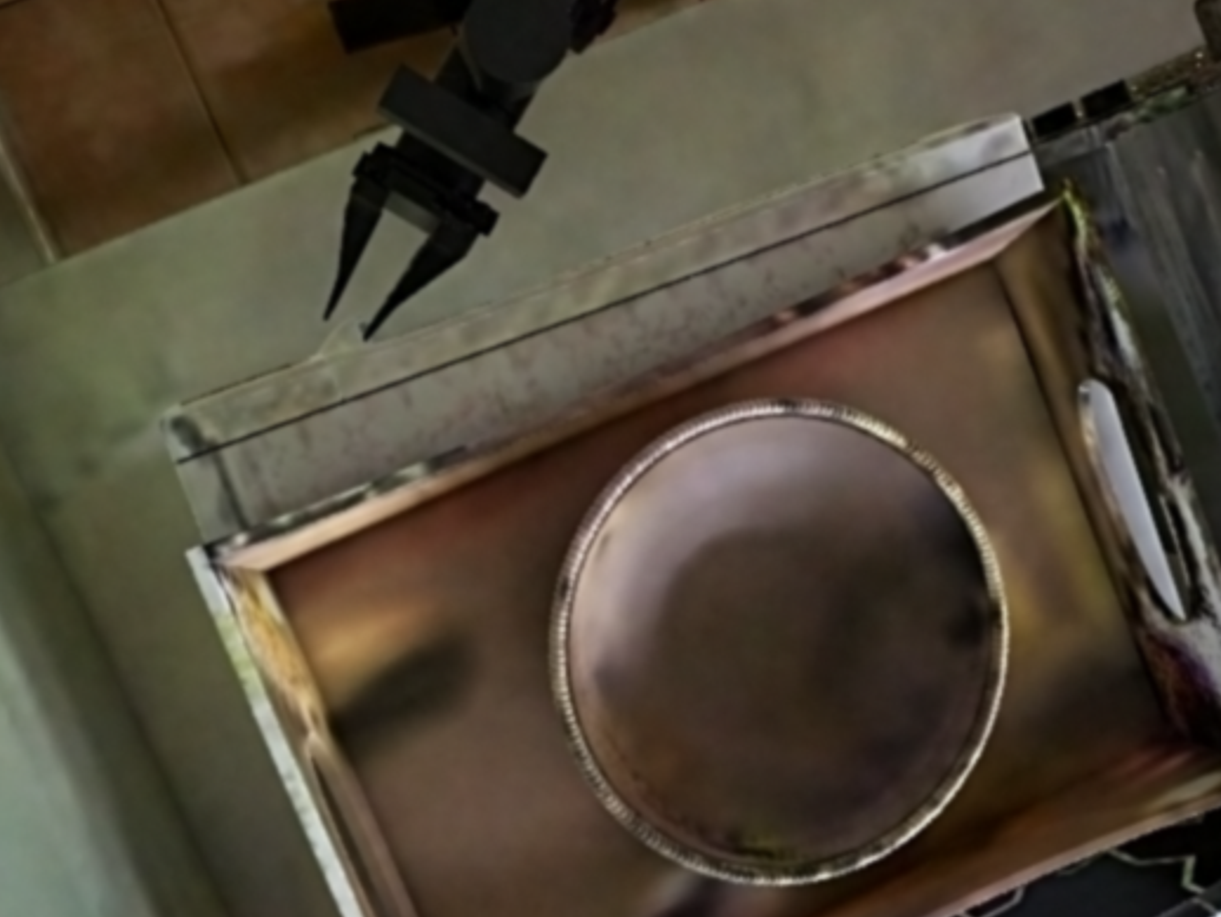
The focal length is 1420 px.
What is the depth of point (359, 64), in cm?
196.0
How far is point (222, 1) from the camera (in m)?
1.923
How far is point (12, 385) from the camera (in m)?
1.006
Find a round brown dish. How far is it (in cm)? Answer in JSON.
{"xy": [729, 722], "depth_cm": 77.6}
